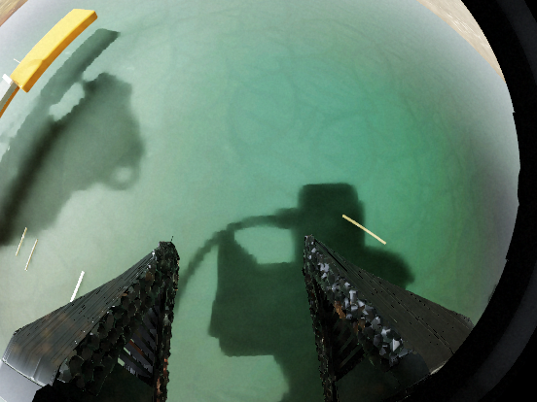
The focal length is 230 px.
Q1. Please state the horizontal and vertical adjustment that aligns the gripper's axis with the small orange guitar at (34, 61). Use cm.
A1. left: 21.2 cm, up: 11.6 cm

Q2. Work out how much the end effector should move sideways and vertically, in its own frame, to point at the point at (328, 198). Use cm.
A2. right: 6.8 cm, down: 1.6 cm

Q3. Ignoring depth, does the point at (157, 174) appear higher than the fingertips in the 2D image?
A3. yes

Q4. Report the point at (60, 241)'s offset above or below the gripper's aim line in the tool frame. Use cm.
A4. down: 4.2 cm

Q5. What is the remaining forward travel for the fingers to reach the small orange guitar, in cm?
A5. about 11.8 cm

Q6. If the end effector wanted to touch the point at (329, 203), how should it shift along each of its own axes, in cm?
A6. right: 6.9 cm, down: 1.8 cm, forward: 6.4 cm

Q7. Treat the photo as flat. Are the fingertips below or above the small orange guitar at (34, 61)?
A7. below

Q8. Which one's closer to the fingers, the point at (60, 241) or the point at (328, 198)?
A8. the point at (328, 198)

